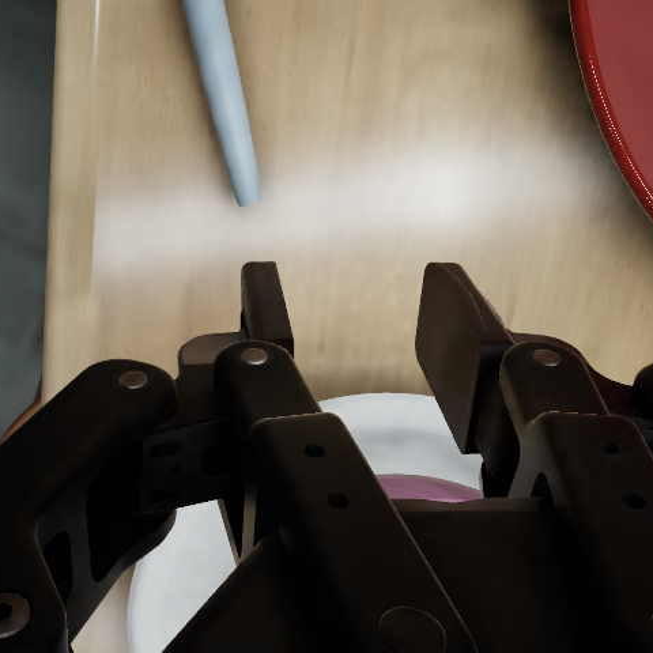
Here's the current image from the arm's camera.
offset fingertips→the marker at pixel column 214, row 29, gripper frame, all three axes
(in centimeters)
Left by 2.5 centimetres, then up by 4.3 centimetres, then forward by 8.4 centimetres
Identify whether pixel column 563, row 216 is left or right of the gripper in the image.
Right
Pixel column 563, row 216 is how far from the camera, in centimeters?
25.5 centimetres
I want to point straight at pixel column 640, row 366. In my camera view, up or down?
Down
Am I, at my fingertips, closer than 5 centimetres to pixel column 267, row 250?
No
Pixel column 640, row 366, left or right of the fingertips, and how much, in centimeters?
Right by 11.4 centimetres
